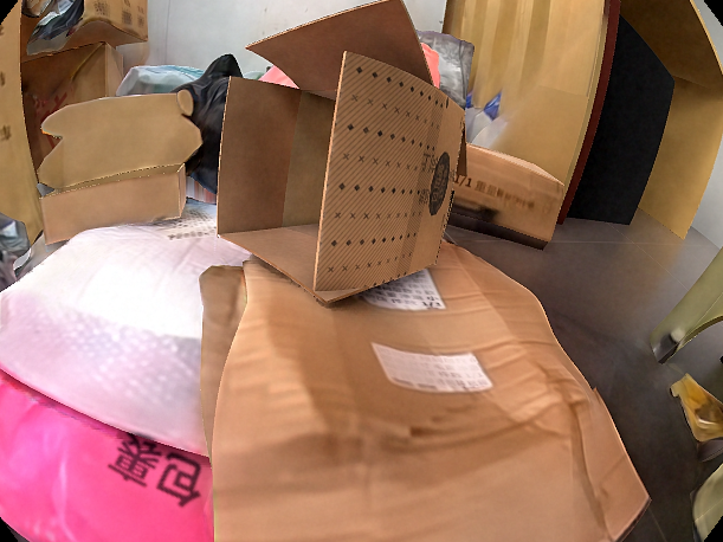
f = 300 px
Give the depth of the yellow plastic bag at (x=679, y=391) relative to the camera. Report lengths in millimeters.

approx. 176 mm

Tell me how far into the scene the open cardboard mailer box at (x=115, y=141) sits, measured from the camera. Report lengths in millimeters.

approx. 267 mm

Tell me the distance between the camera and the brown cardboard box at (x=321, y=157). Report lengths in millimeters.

approx. 269 mm

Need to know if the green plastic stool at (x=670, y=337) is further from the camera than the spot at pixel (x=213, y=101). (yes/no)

no

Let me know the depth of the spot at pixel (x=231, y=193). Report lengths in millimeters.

approx. 214 mm

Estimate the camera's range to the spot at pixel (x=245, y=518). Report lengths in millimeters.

approx. 71 mm

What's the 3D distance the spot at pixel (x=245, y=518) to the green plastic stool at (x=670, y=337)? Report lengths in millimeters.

approx. 425 mm

